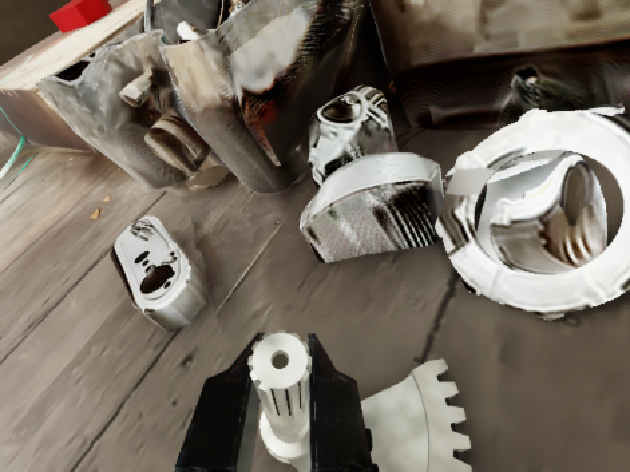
<question>Identify whichever of the grey oval cover at (149,260) and the silver curved metal block at (400,201) lies farther from the camera.</question>
<answer>the grey oval cover</answer>
<question>Can you tell how far the surface at (294,38) is from the camera (inches)?</question>
<answer>approx. 11.3 in</answer>
<question>Report the depth value at the large silver metal ring at (627,154). Measure in inches.</question>
<answer>approx. 6.7 in</answer>
<question>camera distance: the surface at (111,76) less than the surface at (440,433)?</question>
<answer>no</answer>
<question>Can you tell how far the surface at (64,58) is from the camera (inches)?</question>
<answer>approx. 24.3 in</answer>
<question>Give me the range from the camera to the surface at (364,112). Measure in inches.</question>
<answer>approx. 10.7 in</answer>
<question>What distance separates the surface at (165,70) from the camera (inches)?</question>
<answer>approx. 13.4 in</answer>
<question>From this vantage point, how far off is the surface at (43,70) (inches)?</question>
<answer>approx. 24.0 in</answer>
